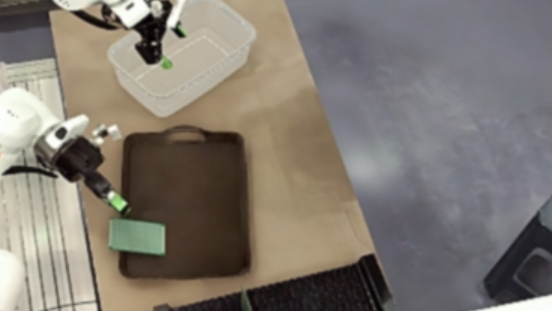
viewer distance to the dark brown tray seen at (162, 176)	2.4 m
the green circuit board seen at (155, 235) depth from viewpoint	2.3 m
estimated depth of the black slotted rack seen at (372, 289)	2.2 m
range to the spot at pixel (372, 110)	3.7 m
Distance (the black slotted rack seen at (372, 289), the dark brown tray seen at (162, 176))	0.6 m
